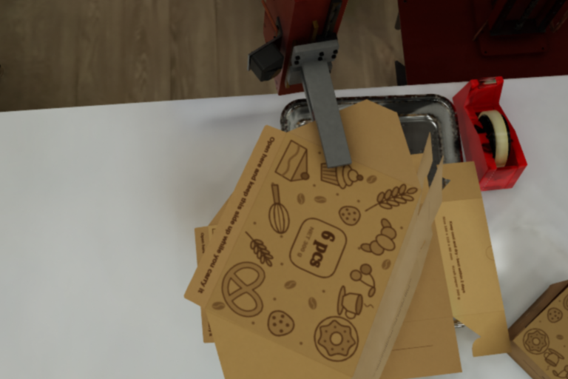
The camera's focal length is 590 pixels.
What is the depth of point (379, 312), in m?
0.53
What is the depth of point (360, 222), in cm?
48.1
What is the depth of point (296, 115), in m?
0.96
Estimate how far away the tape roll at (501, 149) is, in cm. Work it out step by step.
Physical size ≈ 7.6 cm
Edge pixels: (488, 111), (507, 159)
Apparent size = sqrt((507 - 488)^2 + (159 - 111)^2) = 52 px
Distance from the camera = focal length * physical size / apparent size = 590 * 7.6 / 52 = 86.2 cm
